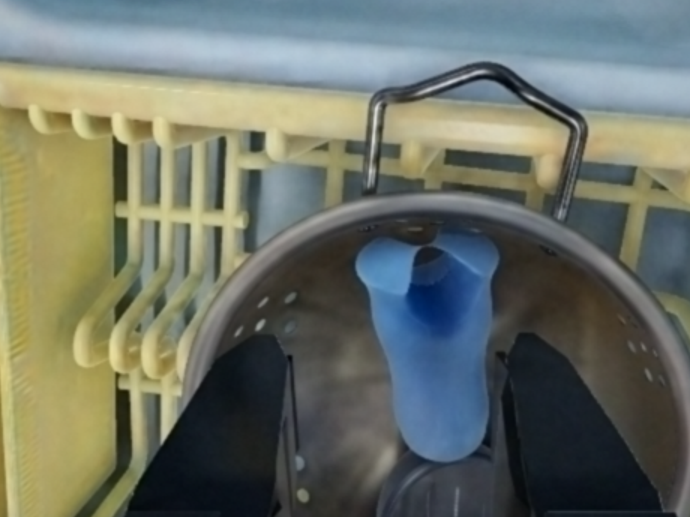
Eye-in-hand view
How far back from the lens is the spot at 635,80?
That's 5.6 inches.

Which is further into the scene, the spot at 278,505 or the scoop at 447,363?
The scoop at 447,363, by depth.

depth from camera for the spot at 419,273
I'd say 5.9 inches.

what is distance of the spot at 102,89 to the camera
It's about 6.0 inches away.

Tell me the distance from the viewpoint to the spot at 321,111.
The spot at 321,111 sits about 5.7 inches away.

